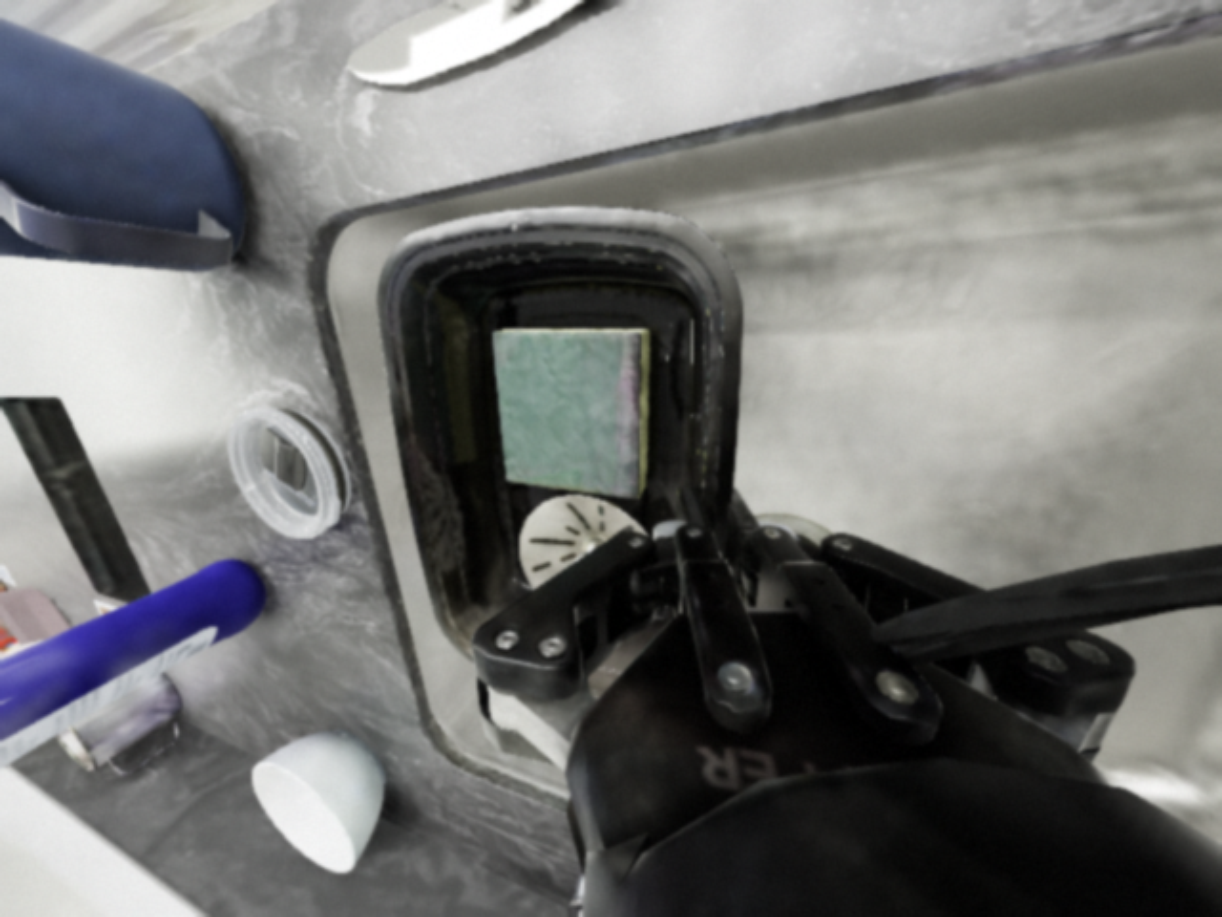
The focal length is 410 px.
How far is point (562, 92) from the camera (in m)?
0.154
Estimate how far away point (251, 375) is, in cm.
26.8
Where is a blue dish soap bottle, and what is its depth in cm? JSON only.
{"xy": [54, 679], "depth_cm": 23.5}
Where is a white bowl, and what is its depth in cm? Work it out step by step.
Location: (335, 797)
Edges: (282, 747), (370, 834)
Span in the image = √((370 − 282)² + (834 − 747)²) = 124 px
Actual span ≈ 10.3 cm
Depth = focal length × actual span / span in the image = 410 × 10.3 / 124 = 34.1 cm
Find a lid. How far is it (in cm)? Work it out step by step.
Location: (304, 488)
Edges: (258, 407), (321, 532)
Span in the image = √((321 − 258)² + (532 − 407)²) = 140 px
Actual span ≈ 8.5 cm
Depth = focal length × actual span / span in the image = 410 × 8.5 / 140 = 24.9 cm
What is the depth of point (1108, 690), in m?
0.073
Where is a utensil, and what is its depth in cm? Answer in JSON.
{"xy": [436, 35], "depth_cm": 15.9}
